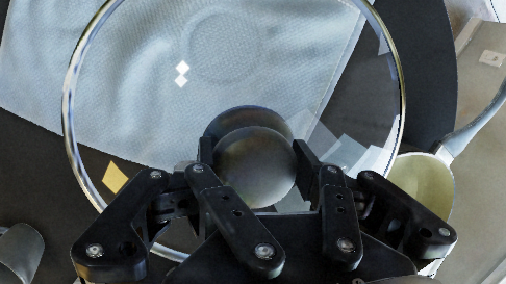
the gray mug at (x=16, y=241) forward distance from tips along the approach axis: 0.114 m
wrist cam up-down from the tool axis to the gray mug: down: 0.212 m
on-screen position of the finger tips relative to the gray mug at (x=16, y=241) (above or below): above
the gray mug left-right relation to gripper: left
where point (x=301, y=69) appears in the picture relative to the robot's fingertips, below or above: above
